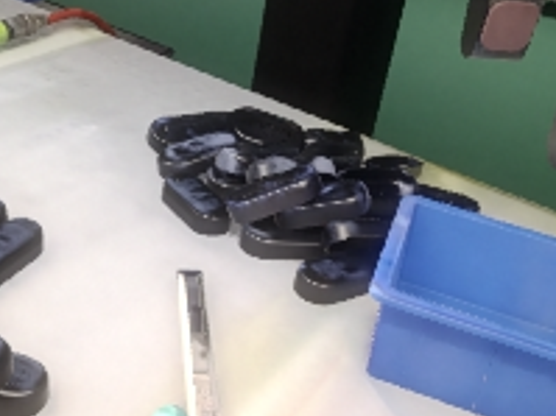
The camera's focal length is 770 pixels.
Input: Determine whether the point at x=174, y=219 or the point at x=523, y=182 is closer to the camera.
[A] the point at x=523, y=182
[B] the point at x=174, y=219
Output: B
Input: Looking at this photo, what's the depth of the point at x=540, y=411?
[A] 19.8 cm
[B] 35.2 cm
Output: B
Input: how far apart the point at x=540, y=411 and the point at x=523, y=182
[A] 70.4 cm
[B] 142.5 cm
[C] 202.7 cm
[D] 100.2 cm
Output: C
